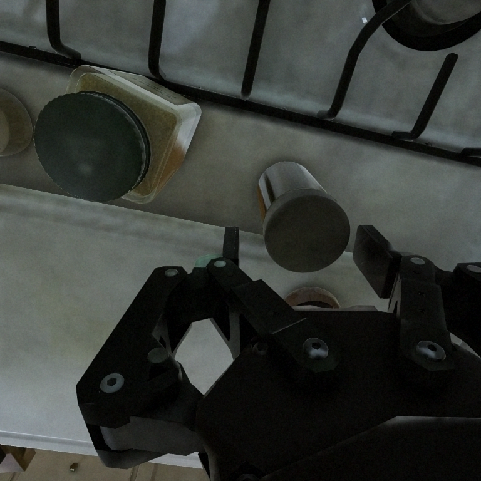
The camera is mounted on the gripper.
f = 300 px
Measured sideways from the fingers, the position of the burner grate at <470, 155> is 13.9 centimeters to the right.
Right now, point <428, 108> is 12.1 centimeters from the gripper tips.
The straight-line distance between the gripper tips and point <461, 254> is 19.0 centimeters.
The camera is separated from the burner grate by 22.4 centimeters.
